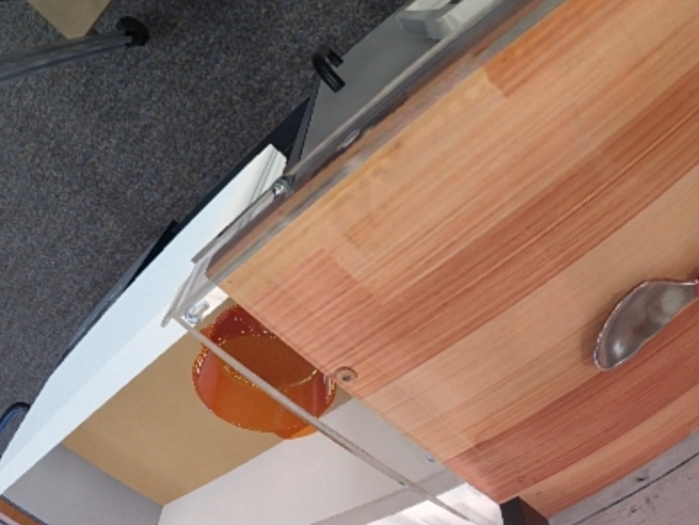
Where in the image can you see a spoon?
[634,308]

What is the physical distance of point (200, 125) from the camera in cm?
63.2

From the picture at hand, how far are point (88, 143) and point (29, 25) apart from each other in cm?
22.4

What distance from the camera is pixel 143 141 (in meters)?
0.640

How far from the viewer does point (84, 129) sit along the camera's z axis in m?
0.622

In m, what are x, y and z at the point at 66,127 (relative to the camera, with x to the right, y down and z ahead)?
(-0.450, -0.219, 0.618)

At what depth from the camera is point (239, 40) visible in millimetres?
570

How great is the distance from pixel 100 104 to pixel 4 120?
0.670 feet

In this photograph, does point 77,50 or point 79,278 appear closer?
point 77,50

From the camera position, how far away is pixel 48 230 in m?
0.712

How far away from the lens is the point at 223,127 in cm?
63.5

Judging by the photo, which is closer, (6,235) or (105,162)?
(105,162)

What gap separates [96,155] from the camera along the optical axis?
0.647m

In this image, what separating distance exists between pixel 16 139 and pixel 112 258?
0.280 metres

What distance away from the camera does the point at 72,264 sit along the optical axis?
2.462ft

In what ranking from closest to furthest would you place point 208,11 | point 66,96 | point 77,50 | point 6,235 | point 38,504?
point 38,504, point 77,50, point 208,11, point 66,96, point 6,235

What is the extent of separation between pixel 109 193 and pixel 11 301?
0.400m

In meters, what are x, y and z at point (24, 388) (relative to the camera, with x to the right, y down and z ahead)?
(-0.827, 0.329, 0.940)
